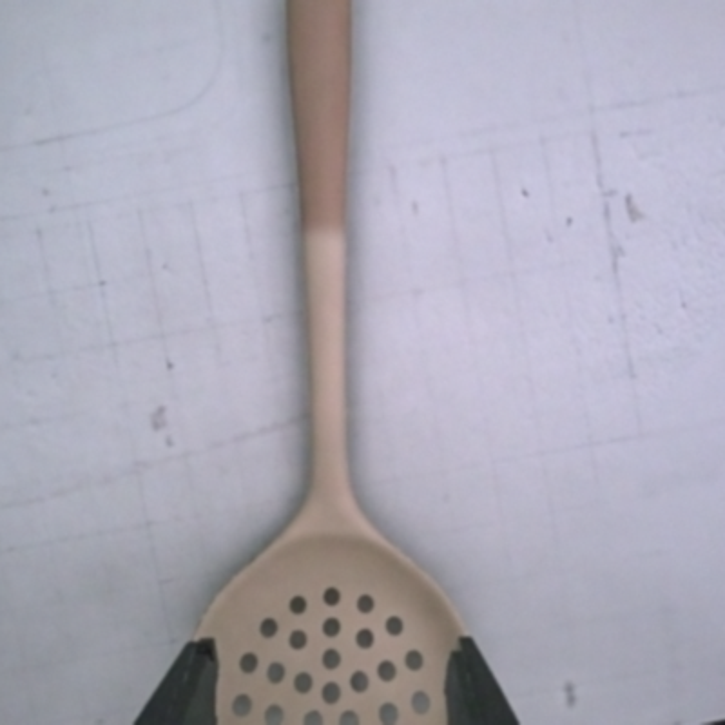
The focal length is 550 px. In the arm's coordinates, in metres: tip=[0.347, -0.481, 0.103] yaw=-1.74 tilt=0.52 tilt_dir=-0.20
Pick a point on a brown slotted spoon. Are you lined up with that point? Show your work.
Brown slotted spoon: pixel (397, 582)
Spot straight below the gripper: (336, 511)
Error right in the image ≈ 0.023 m
Error up in the image ≈ -0.028 m
Image right, in the arm's axes = (cos(yaw), sin(yaw)) = (cos(-1.74), sin(-1.74)) = (-0.168, -0.986)
Image up, in the arm's axes = (-sin(yaw), cos(yaw)) = (0.986, -0.168)
Move = error right × image right + error up × image up = 0.023 × (-0.168, -0.986) + (-0.028) × (0.986, -0.168) = (-0.031, -0.018) m
Target = tip + move = (0.347, -0.481) + (-0.031, -0.018) = (0.316, -0.499) m
Distance to move = √((-0.031)² + (-0.018)²) = 0.036 m
Lined up (within 0.02 m)? 0.036 ≥ 0.02, so no
